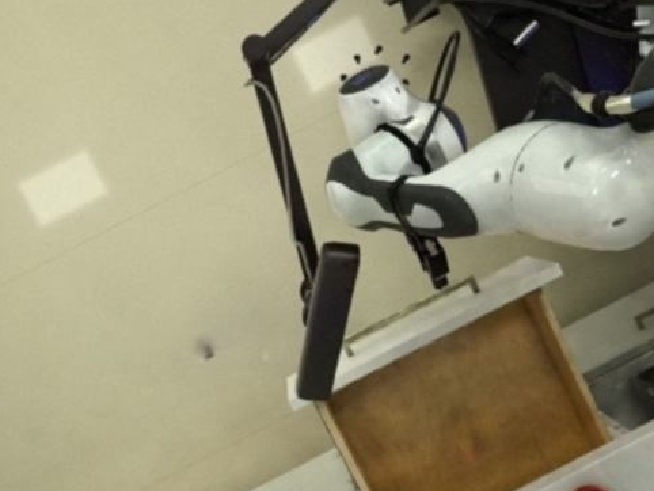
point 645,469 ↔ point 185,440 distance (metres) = 1.2
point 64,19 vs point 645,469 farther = point 64,19
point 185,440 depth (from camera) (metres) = 2.0
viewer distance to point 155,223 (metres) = 2.0
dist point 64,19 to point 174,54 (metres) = 0.3
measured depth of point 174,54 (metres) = 2.0
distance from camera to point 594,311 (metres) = 2.0
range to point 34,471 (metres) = 2.0
